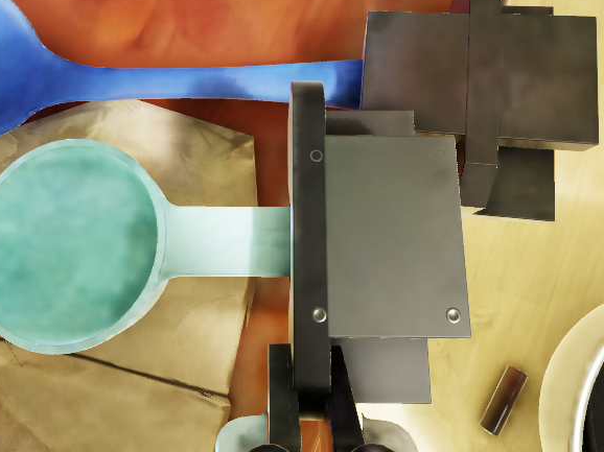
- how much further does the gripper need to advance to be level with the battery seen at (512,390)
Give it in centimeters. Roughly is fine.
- 15 cm
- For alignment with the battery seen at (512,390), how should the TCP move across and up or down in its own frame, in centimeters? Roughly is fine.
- right by 16 cm and down by 14 cm
